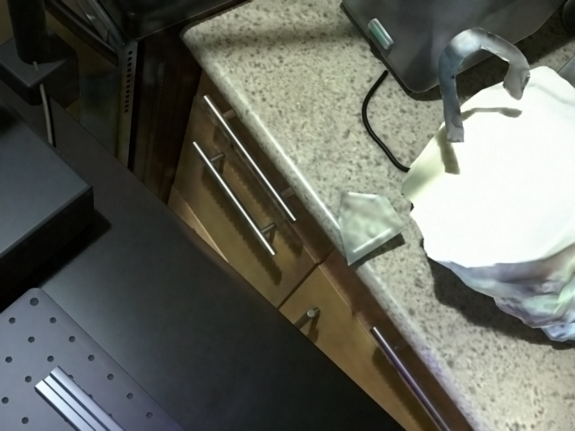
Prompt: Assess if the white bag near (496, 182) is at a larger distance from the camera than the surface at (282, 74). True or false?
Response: False

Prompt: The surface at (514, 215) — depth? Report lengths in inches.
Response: 24.0

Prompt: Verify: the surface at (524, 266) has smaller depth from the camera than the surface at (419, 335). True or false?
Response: True

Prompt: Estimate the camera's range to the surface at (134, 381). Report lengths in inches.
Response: 24.9

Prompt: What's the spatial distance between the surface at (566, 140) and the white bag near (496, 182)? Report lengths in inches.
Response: 3.3

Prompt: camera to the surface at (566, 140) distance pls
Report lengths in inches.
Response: 26.1

